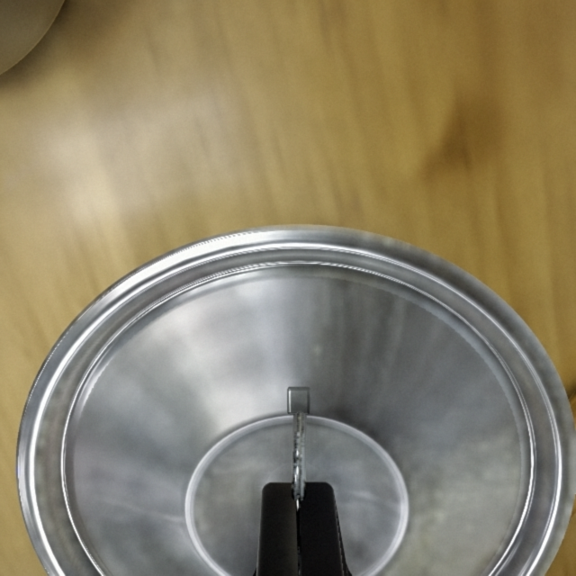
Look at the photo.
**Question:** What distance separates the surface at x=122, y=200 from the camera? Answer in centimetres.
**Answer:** The surface at x=122, y=200 sits about 18.3 centimetres away.

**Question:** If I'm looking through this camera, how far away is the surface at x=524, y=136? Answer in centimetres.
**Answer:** Looks like 17.7 centimetres.

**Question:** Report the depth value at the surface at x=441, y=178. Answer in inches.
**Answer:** Around 7.1 inches.

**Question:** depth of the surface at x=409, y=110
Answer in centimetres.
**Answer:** Approximately 17.4 centimetres.

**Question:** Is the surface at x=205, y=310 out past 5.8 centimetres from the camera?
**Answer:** yes

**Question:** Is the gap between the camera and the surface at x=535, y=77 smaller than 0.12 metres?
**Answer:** no

